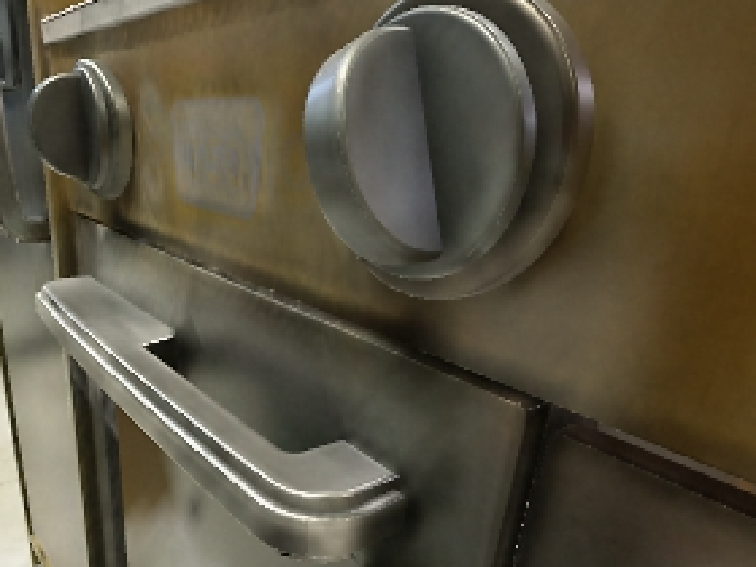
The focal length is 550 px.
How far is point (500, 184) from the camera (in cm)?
9.2
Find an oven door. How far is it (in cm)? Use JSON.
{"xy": [290, 541], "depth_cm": 12.9}
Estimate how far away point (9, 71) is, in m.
0.357
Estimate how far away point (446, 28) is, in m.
0.094
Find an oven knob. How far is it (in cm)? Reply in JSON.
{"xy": [398, 198], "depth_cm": 9.7}
